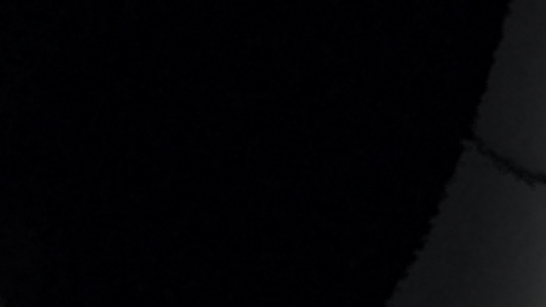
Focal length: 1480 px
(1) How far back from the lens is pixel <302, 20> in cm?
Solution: Looks like 8.9 cm.
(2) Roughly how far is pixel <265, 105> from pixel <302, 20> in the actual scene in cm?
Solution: ~0.6 cm
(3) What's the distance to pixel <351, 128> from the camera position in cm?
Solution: 9.4 cm.
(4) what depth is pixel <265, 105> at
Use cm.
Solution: 9.2 cm or so.
